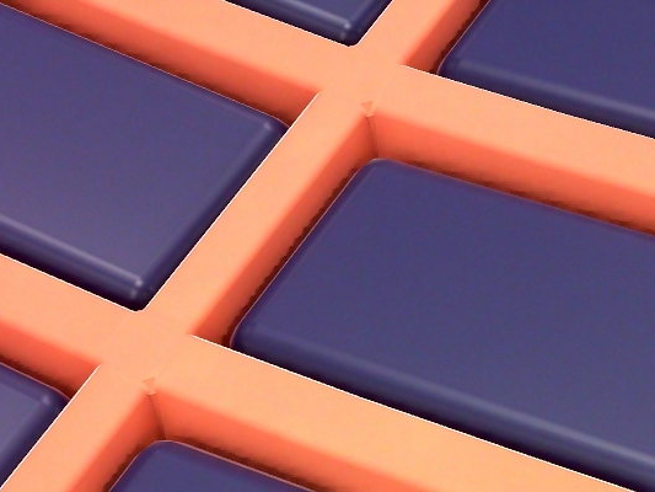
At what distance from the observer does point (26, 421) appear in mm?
490

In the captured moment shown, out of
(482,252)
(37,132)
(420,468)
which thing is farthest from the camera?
(37,132)

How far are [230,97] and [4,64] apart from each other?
1.78 inches

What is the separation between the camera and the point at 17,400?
0.49 metres

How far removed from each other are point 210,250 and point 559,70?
3.08 inches

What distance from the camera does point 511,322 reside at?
0.49 meters

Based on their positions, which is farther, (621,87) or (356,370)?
(621,87)

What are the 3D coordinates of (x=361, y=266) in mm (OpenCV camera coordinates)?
(6, 4, 504)

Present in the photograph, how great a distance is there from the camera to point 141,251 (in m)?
0.51

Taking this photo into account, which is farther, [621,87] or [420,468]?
[621,87]

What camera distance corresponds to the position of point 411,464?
0.46 metres

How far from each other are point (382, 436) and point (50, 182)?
0.10 meters

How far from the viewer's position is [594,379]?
0.47 metres

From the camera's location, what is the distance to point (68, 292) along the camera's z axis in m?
0.50

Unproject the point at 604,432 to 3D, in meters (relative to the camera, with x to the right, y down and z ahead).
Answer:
(0.047, 0.031, 0.465)

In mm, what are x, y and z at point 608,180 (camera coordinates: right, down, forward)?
(51, -12, 503)

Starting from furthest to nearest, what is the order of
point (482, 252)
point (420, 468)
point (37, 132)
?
point (37, 132) → point (482, 252) → point (420, 468)

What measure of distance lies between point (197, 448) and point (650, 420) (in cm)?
8.0

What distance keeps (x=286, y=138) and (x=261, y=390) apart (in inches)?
2.44

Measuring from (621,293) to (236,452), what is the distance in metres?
0.07

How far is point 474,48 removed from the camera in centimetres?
53.9

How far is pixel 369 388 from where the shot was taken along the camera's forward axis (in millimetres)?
485
